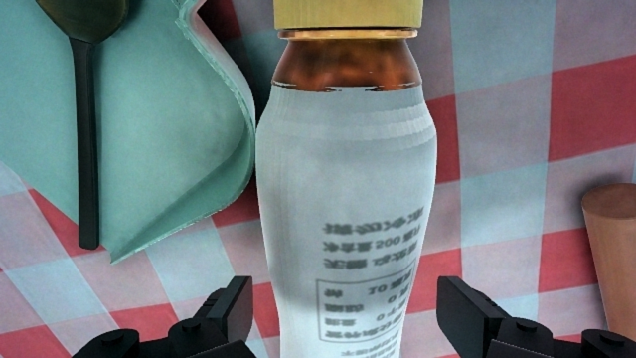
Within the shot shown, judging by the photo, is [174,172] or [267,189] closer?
[267,189]

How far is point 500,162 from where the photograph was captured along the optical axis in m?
0.15

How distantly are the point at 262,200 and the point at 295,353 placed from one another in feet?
0.21

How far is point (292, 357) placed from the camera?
5.00 inches

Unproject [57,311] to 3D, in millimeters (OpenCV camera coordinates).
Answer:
(-148, 75, 181)

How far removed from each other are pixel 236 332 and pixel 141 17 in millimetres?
119

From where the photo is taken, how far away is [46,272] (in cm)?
16.9

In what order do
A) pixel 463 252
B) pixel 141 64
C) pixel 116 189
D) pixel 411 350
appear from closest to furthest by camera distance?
1. pixel 141 64
2. pixel 116 189
3. pixel 463 252
4. pixel 411 350

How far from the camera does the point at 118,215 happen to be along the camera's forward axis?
0.502 ft

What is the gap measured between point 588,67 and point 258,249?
16.6 centimetres

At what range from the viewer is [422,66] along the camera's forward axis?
5.03 inches

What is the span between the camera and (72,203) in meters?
0.15

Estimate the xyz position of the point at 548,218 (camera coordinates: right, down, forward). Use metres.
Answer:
(0.114, 0.019, 0.158)

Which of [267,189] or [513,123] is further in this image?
[513,123]

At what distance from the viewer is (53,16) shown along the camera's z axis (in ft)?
0.37

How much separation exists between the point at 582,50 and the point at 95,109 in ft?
0.65

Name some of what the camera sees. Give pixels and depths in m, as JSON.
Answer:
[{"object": "spoon", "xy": [92, 21], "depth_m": 0.118}, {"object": "white bottle", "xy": [316, 145], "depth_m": 0.082}]

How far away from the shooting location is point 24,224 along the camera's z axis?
157mm
